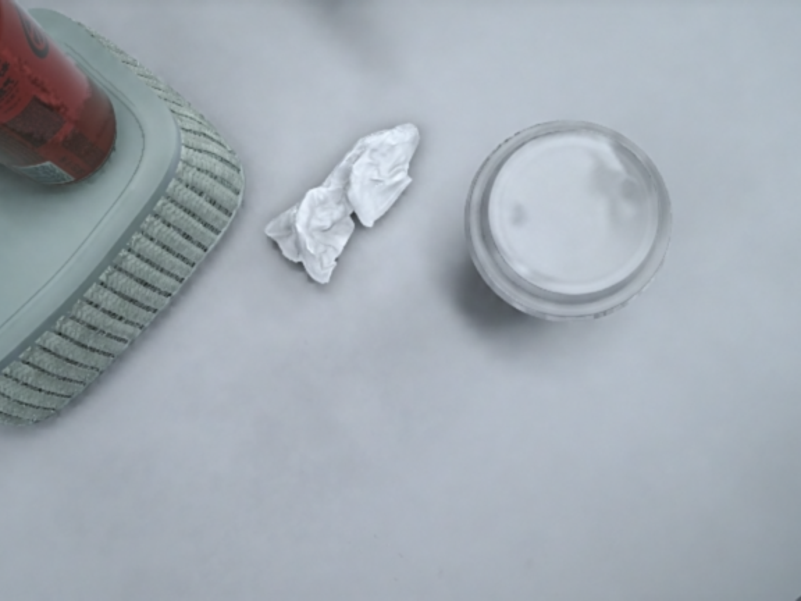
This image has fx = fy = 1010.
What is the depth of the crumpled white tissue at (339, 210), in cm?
56.9
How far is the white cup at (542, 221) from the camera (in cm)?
44.2
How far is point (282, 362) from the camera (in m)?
0.574
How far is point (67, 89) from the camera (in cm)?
41.7
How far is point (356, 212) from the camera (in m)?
0.566
